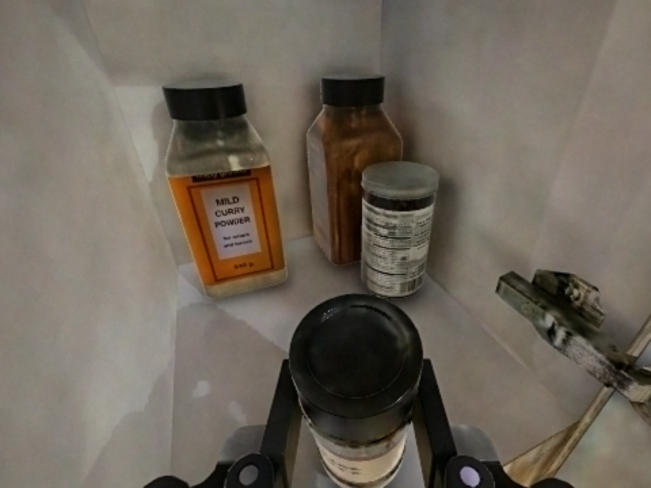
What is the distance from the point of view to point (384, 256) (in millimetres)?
257

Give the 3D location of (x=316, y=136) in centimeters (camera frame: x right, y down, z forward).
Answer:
(-0.6, -9.5, 28.3)

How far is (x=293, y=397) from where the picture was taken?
10.6cm

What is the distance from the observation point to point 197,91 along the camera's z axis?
218 millimetres

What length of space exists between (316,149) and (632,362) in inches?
9.99

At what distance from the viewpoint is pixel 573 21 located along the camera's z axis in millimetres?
140

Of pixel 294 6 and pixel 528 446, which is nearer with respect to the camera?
pixel 528 446

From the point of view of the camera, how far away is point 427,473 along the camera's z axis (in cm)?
9.3

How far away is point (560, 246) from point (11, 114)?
245 mm

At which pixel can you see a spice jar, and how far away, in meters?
(365,472), 0.129 meters

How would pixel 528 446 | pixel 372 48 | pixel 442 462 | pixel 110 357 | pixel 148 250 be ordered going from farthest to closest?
1. pixel 372 48
2. pixel 148 250
3. pixel 528 446
4. pixel 110 357
5. pixel 442 462

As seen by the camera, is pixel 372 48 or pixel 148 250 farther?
pixel 372 48

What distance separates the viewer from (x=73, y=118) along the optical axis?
165mm

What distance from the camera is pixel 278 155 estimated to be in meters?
0.32

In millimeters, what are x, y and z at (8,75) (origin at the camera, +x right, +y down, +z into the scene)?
(-106, -57, 118)

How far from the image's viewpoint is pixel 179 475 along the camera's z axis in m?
0.18

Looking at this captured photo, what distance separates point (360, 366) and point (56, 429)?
0.289 feet

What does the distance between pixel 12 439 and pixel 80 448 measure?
1.21 inches
